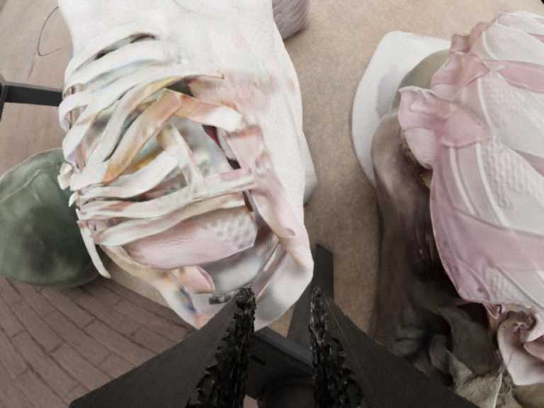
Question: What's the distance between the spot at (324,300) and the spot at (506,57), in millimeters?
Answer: approximately 165 millimeters

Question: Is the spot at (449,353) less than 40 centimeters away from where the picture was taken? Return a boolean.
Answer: true

